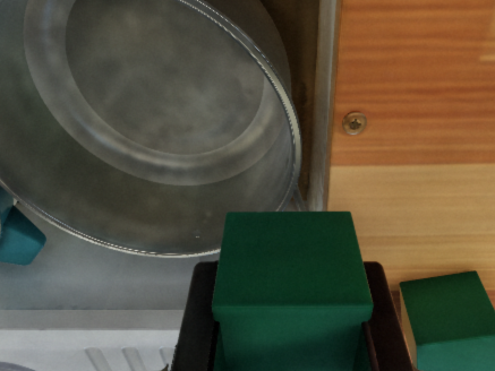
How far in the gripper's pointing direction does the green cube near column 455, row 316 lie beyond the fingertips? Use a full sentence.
To be level with the green cube near column 455, row 316, the gripper must still advance 3 cm.
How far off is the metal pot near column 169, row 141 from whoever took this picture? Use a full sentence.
The scene depth at the metal pot near column 169, row 141 is 23 cm.
